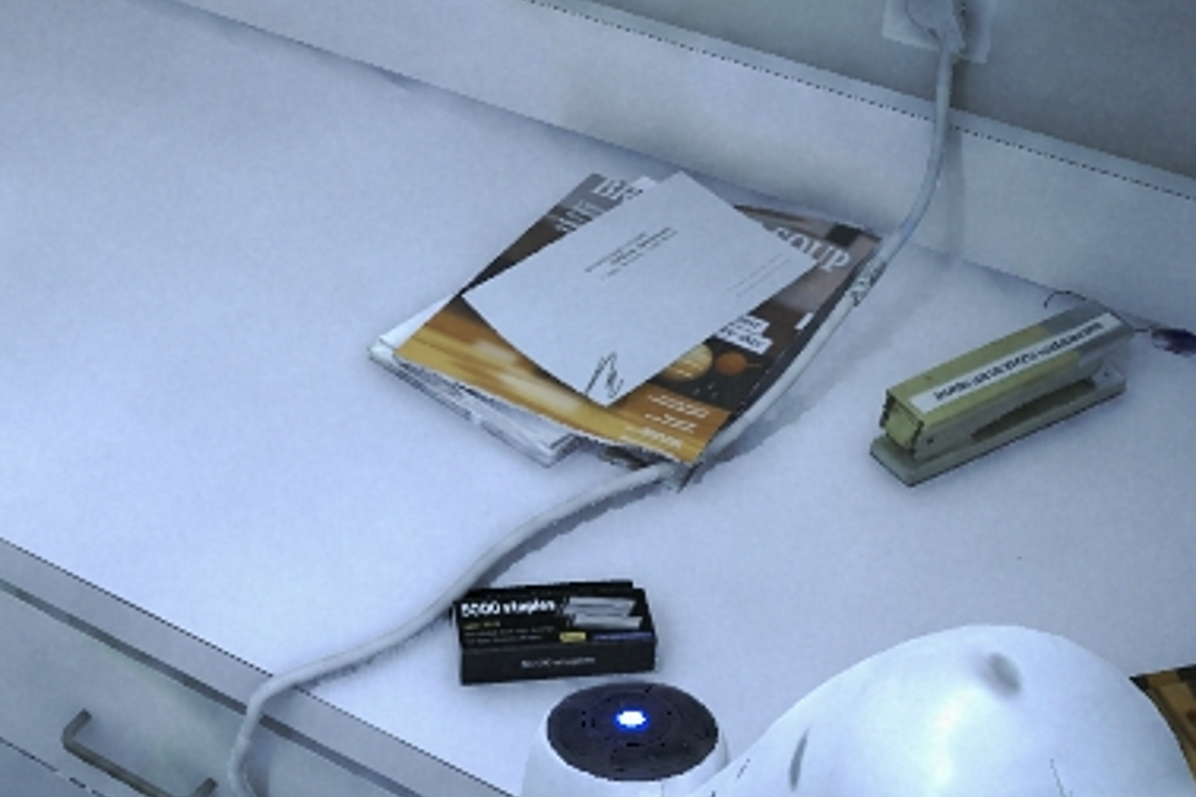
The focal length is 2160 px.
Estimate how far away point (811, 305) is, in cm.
143.2
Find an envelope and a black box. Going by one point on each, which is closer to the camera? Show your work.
Envelope: pixel (672, 276), depth ≈ 145.8 cm
Black box: pixel (498, 637), depth ≈ 120.5 cm
Comparison: 120.5 < 145.8
Closer to the camera: black box
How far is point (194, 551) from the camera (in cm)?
131.3
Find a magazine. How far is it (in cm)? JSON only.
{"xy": [694, 393], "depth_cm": 136.9}
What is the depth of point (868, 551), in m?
1.286
